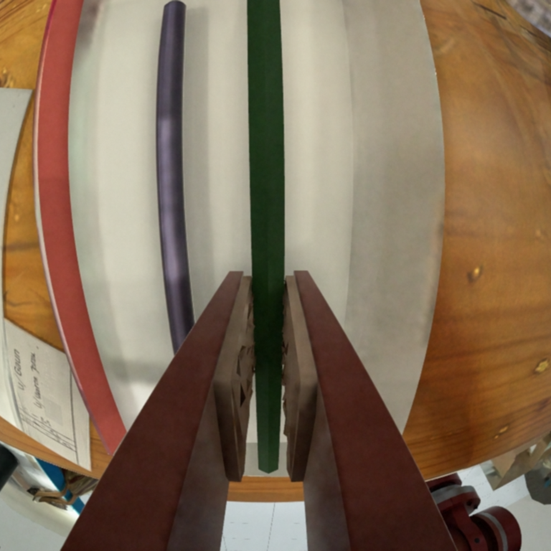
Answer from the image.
(1) From the wrist camera, does the purple pen near (168,41) show up left or right of the gripper?
(1) right (2) left
Solution: (2)
(2) In the image seen by the wrist camera, must the arm shift upward or downward to aim at the purple pen near (168,41)?
(1) up (2) down
Solution: (1)
